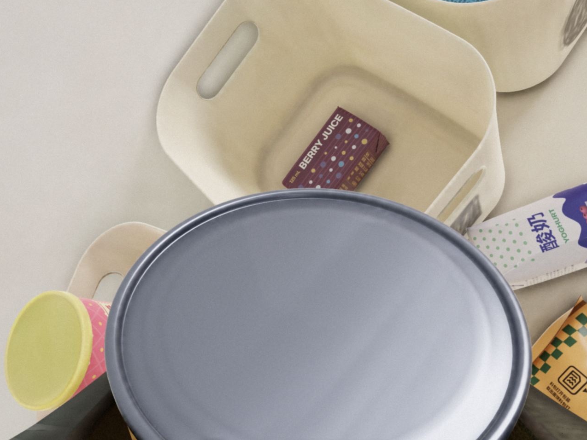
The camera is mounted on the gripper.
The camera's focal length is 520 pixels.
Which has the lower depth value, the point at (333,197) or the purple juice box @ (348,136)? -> Pretty sure it's the point at (333,197).
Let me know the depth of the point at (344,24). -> Roughly 16.9 in.
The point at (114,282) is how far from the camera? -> 19.7 in.
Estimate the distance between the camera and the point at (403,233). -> Looks like 4.0 in.
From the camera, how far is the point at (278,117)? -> About 20.5 in.
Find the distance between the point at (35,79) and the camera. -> Estimated at 14.1 in.
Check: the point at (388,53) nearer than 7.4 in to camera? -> No.
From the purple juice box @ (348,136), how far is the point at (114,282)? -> Around 10.2 in, point to point.
